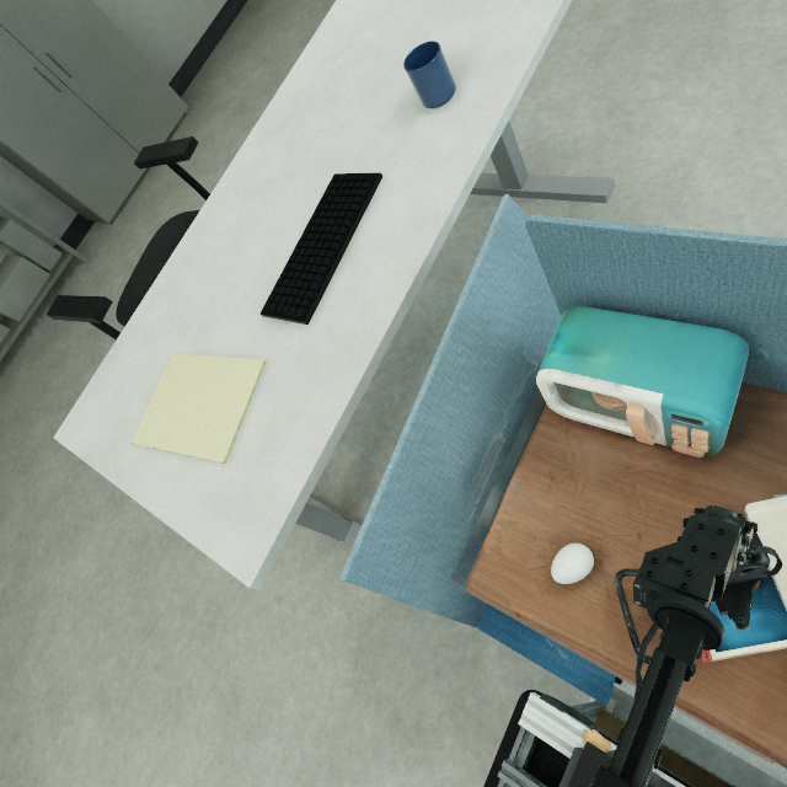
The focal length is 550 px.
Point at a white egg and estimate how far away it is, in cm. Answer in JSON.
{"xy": [578, 562], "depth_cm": 67.0}
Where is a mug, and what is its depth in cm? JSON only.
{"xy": [431, 91], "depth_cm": 110.6}
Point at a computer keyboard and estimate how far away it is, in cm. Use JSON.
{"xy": [335, 220], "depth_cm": 111.2}
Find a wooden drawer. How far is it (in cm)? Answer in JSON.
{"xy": [751, 649], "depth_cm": 52.7}
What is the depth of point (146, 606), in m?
1.896
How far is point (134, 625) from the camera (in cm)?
188.7
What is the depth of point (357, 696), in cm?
143.4
